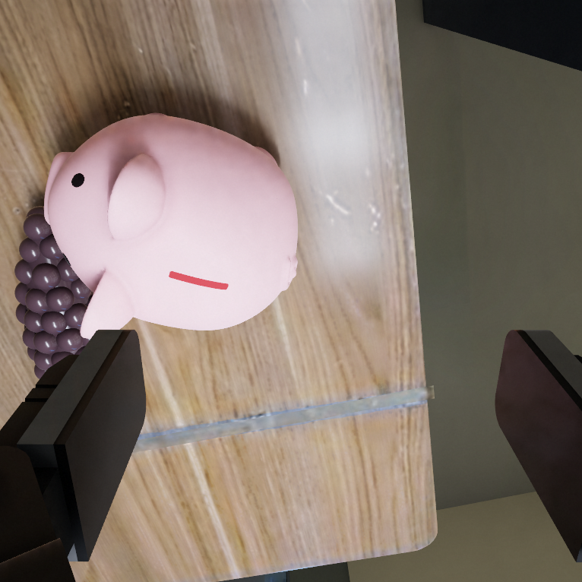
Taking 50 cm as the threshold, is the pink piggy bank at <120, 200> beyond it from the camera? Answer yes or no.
No
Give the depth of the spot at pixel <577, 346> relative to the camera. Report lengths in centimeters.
157
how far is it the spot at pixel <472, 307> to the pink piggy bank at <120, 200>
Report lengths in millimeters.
1361
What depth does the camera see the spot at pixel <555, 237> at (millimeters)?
1393
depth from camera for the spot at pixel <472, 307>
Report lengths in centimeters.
149
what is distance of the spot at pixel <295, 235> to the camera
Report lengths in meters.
0.33
